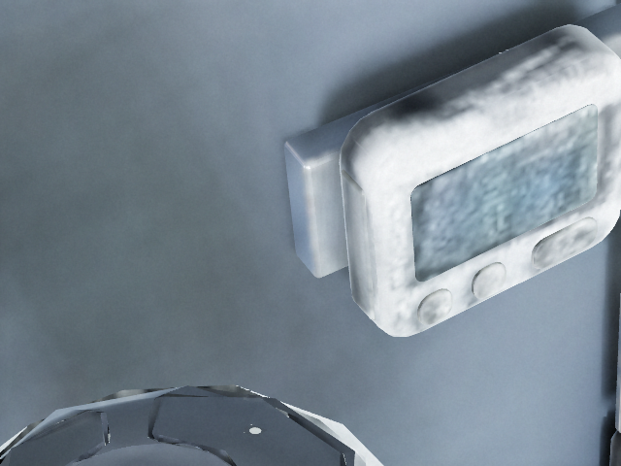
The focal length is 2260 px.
[request] Does the gap between the lens and the white timer seen at (x=418, y=219) exceed 0.2 meters? Yes or no?
[reply] yes
[request] What's the camera's distance to pixel (x=310, y=411)?
[reply] 0.610 meters
[request] Depth of pixel (x=349, y=241) from the viewer?
[reply] 0.545 meters
[request] Is pixel (x=363, y=47) in excess of 0.8 meters from the lens? Yes or no?
[reply] no
[request] Looking at this photo, what's the depth of pixel (x=358, y=170)?
[reply] 0.525 meters
[request] What distance is pixel (x=418, y=111) from the camera at?
[reply] 0.527 meters
[request] How far away from the viewer does pixel (x=84, y=39) sit?
[reply] 0.498 meters
